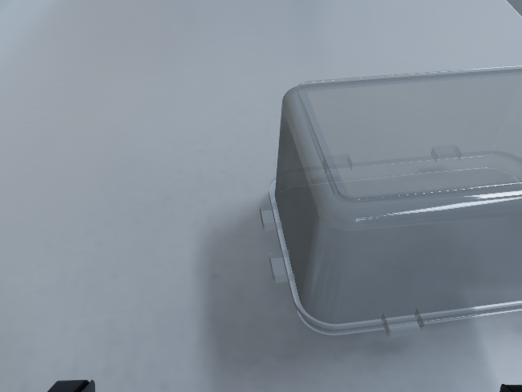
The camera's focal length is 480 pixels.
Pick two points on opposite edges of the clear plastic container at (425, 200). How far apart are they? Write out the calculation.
Real size ≈ 13.8 cm
Edge pixels: (455, 69), (474, 317)
Size in pixels = √((474 − 455)² + (317 − 69)²) = 249 px
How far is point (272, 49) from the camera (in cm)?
47.9
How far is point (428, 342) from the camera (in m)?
0.241
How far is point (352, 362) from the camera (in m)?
0.233
